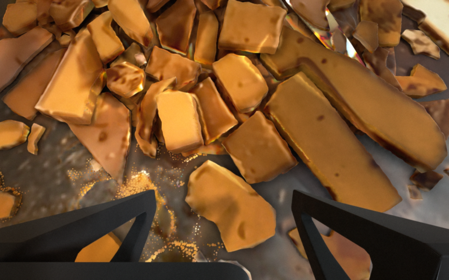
You're looking through the wrist camera. How would you move to aim straight at the spot at [41, 206]? Report lengths in centimetres.
Roughly 15.7 cm left and 3.2 cm down.

Relative to the gripper, is the long golden-brown bar located at [388, 128] on the left?
nope

Left or right of the gripper: the spot at [262, 132]?
I'd say right.

What's the remaining forward stroke to the small golden-brown block located at [254, 89]? Report lengths in centimetres.
That'd be 6.1 cm.

Project the fingertip-to-orange-brown square slab located at [274, 156] vector onto the approach axis: how long is it? Report lengths in centimetres.
3.4 cm forward.

am I lined up on the small golden-brown block located at [254, 89] to within 3.9 cm
nope

Could you work out the full three-part move from my fingertips to the spot at [188, 160]? Report lengths in centimetres.
Head 3.3 cm left, 0.1 cm up and 6.0 cm forward.

Do I correct left or right to get aligned with the orange-brown square slab located at [274, 156]?
The orange-brown square slab located at [274, 156]? right.

